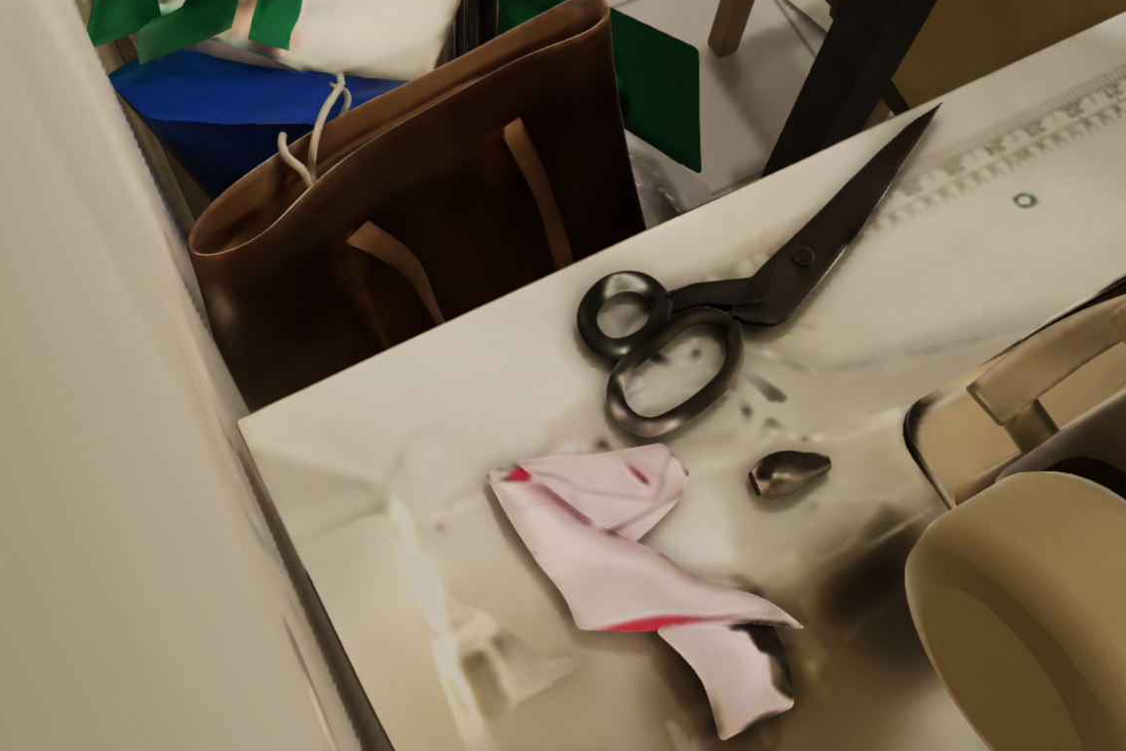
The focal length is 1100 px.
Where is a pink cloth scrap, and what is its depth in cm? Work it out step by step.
Pixel: (615, 586)
Edges: (564, 455), (760, 722)
Size in the image = √((760 − 564)² + (722 − 455)²) = 331 px
Physical size ≈ 12.4 cm
Distance from the camera = focal length × physical size ÷ size in the image = 1100 × 12.4 ÷ 331 = 41.2 cm
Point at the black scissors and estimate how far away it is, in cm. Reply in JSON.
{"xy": [771, 295], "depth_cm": 48.1}
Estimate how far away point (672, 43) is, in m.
1.066
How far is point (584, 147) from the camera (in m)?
0.727
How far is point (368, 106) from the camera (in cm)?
65.0
